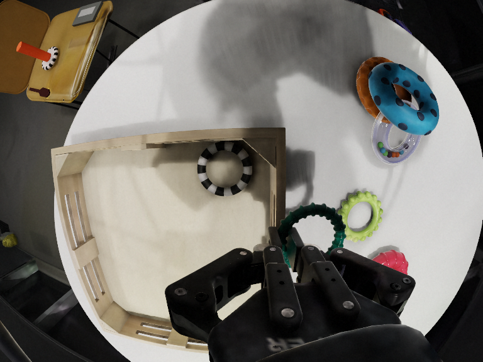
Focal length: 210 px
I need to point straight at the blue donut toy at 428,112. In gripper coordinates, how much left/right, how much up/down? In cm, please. Shift 16.2 centimetres to the right and 12.0 centimetres up.
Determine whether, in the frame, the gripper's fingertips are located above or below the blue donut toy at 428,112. In the frame, the gripper's fingertips are below the blue donut toy at 428,112.
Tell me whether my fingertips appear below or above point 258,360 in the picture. The fingertips appear above point 258,360 in the picture.
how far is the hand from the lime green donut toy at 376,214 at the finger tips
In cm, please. It's 15.4 centimetres.
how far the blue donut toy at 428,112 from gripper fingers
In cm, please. 20.2 centimetres in a straight line.
